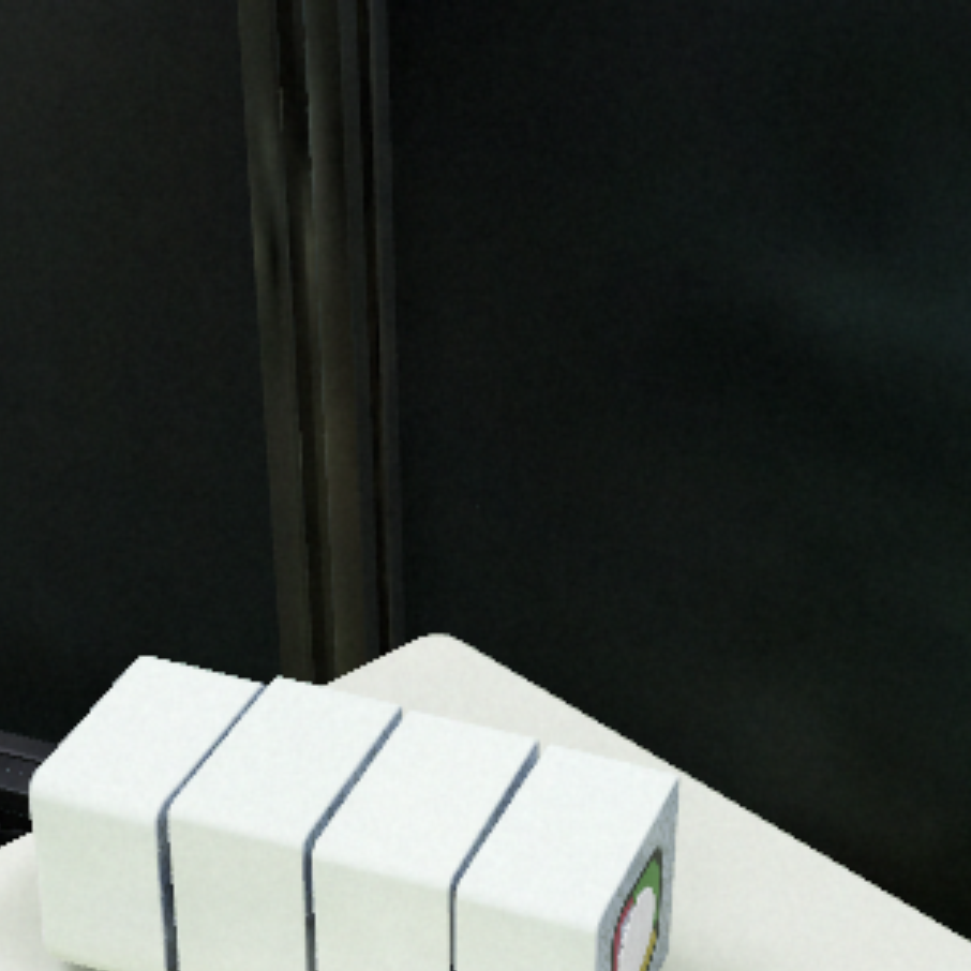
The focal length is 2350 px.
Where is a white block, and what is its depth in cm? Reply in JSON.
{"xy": [168, 715], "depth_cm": 35.3}
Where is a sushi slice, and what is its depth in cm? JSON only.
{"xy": [419, 779], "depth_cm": 34.6}
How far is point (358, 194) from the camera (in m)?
0.429
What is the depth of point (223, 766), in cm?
34.4
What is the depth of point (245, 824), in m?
0.334
